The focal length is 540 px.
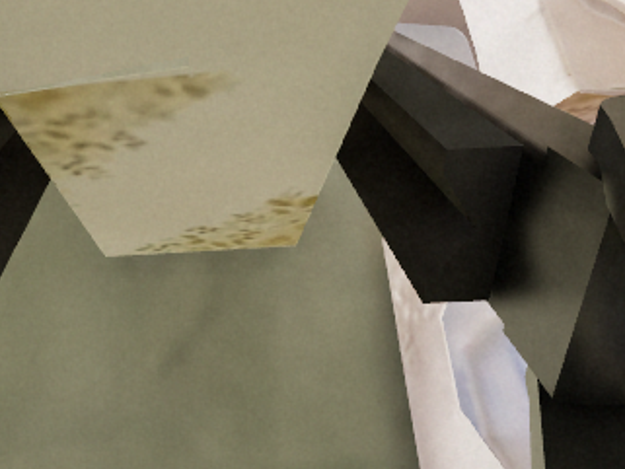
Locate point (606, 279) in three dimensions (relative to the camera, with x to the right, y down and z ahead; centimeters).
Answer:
(2.3, 0.3, 5.2)

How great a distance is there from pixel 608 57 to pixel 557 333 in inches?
4.46

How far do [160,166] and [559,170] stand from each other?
61mm

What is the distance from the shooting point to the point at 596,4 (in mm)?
151

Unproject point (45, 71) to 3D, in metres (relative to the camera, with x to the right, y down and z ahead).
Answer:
(-0.032, -0.020, 0.059)

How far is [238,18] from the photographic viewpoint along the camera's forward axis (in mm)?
58

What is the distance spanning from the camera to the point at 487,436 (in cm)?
19.2

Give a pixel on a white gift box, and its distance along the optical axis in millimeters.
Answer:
(238,59), 65 millimeters

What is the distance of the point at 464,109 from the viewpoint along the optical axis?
0.222 ft

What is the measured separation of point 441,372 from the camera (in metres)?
0.182

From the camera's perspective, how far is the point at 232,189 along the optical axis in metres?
0.107

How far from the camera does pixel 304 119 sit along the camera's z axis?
0.085 metres

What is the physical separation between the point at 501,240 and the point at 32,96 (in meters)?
0.058

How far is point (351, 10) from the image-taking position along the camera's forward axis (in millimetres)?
62
